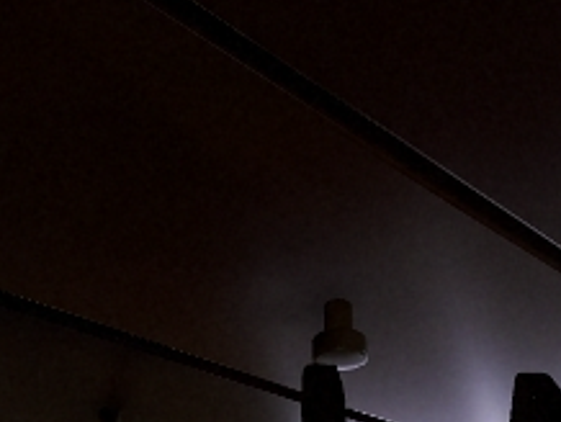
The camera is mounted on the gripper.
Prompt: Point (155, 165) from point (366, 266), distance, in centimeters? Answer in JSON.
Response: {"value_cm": 6.4}

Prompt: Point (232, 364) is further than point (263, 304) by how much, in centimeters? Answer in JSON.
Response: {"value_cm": 3.5}

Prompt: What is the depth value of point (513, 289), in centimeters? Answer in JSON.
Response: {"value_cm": 21.5}

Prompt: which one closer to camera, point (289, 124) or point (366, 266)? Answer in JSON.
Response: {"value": "point (289, 124)"}

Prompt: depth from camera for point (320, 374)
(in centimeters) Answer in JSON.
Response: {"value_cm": 15.5}

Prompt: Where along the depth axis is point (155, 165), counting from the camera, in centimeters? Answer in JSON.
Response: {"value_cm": 17.0}

